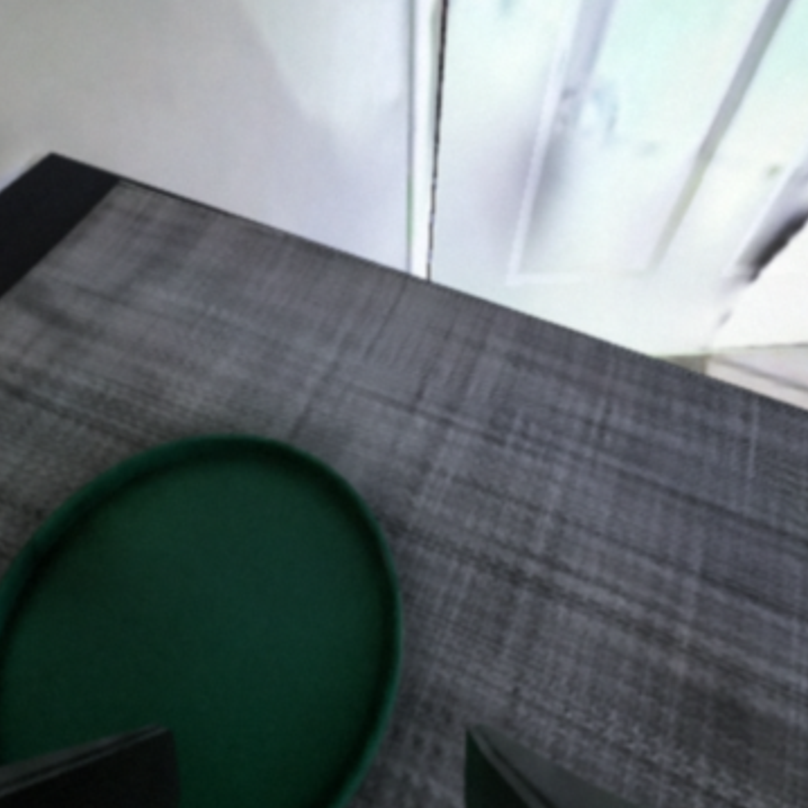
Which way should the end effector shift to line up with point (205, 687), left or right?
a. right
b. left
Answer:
b
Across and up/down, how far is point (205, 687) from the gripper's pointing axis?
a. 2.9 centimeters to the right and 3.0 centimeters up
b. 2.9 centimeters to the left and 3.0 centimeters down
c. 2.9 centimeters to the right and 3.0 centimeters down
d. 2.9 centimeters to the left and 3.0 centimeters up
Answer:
b
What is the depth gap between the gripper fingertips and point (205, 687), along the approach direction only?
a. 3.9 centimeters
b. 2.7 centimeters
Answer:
a
